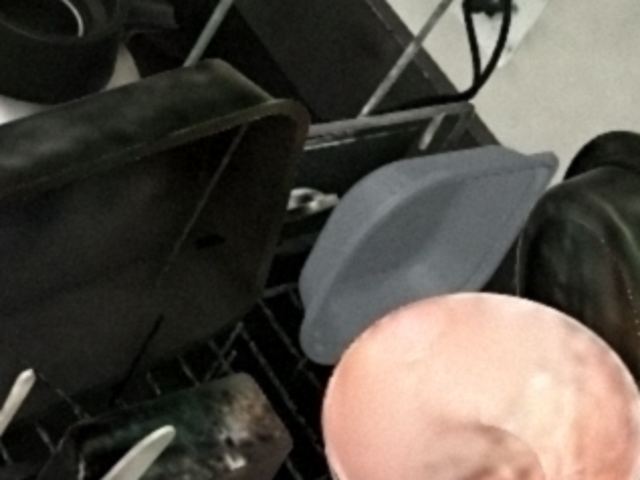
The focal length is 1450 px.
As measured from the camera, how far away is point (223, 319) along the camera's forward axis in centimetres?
75.6

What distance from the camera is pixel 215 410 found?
0.65 metres

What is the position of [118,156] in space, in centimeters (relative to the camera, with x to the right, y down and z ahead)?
(-8.1, -3.4, 59.1)

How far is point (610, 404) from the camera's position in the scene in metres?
0.69

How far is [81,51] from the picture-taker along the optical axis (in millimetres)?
754

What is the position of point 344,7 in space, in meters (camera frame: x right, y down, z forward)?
(0.017, -0.167, 1.029)

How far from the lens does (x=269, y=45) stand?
3.600ft

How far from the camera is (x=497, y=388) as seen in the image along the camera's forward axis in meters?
0.73

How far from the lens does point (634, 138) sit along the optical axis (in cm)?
71.8

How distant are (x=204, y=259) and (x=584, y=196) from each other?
200 mm

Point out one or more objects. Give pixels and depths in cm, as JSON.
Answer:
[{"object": "pink bowl", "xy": [505, 378], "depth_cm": 72.7}, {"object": "dish rack", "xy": [340, 170], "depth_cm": 83.4}]

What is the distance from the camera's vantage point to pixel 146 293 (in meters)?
0.75
